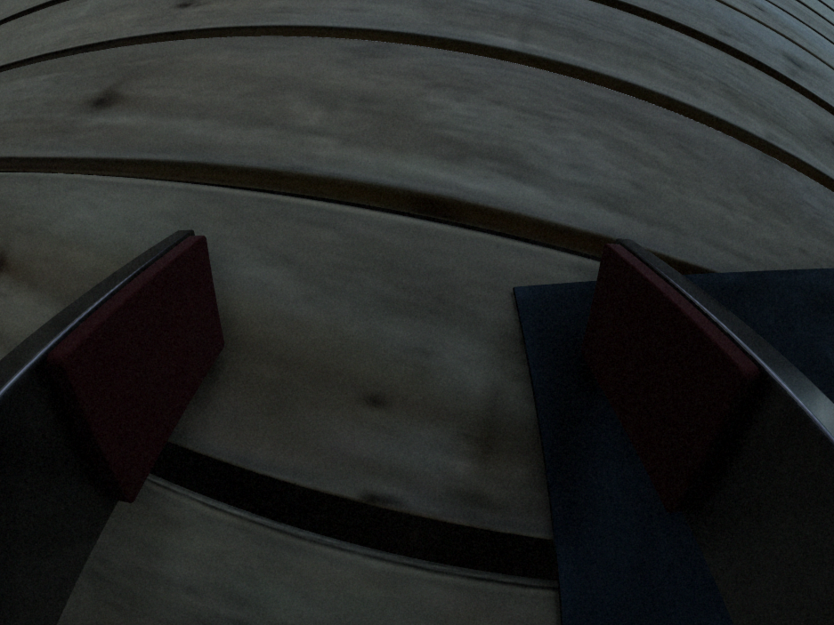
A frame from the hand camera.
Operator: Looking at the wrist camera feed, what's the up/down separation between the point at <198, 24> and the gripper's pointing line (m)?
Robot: up 0.073
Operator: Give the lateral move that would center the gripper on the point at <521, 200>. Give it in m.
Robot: right 0.028
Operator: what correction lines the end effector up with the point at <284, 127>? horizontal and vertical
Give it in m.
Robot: left 0.033; up 0.027
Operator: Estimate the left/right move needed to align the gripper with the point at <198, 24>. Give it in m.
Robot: left 0.083
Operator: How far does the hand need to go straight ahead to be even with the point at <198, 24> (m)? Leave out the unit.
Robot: 0.105
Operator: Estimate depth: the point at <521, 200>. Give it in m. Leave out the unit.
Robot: 0.101
